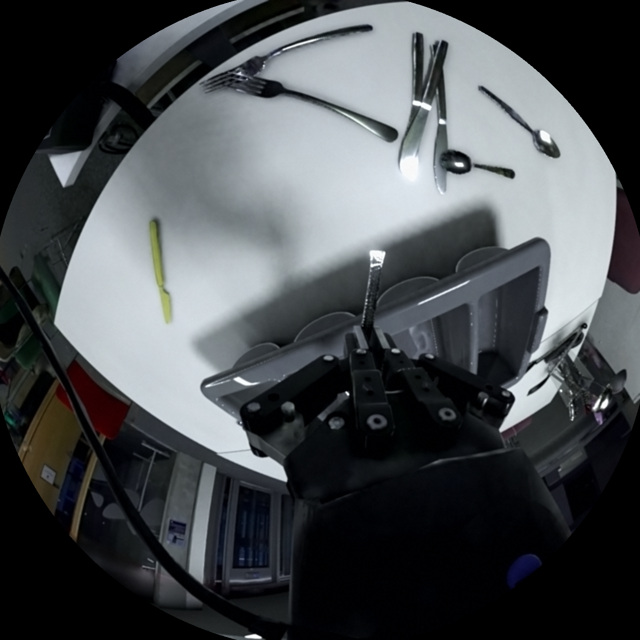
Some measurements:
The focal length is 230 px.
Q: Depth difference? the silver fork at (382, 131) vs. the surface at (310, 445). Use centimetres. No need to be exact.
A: 12 centimetres
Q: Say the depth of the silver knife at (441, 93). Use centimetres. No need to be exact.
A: 14 centimetres
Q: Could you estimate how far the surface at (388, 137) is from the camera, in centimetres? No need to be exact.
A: 19 centimetres
